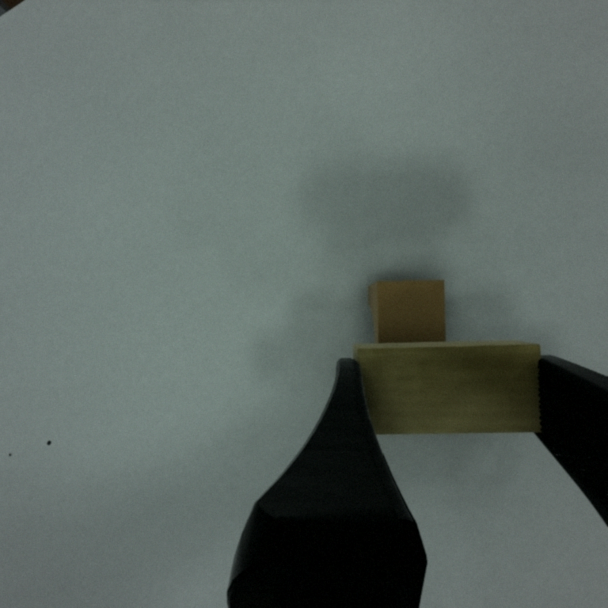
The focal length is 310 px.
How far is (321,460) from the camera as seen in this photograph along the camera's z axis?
0.06 meters

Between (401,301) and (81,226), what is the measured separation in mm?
171

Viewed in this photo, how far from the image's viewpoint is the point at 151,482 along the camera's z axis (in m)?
0.17

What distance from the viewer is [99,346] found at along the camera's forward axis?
16.8 centimetres

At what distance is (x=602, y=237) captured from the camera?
0.16 metres

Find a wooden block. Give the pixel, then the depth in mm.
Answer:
(416, 397), 101 mm

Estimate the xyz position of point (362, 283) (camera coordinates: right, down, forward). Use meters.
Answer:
(0.030, -0.011, 0.162)

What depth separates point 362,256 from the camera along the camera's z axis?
0.16m

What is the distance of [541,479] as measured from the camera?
157 mm

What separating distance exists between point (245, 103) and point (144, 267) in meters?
0.10

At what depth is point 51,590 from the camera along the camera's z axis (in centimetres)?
16.6

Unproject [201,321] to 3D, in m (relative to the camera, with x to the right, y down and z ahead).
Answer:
(-0.054, 0.009, 0.166)

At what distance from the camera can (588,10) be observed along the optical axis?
0.16 m

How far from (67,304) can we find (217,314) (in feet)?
0.27

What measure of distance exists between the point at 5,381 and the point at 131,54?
0.625 feet
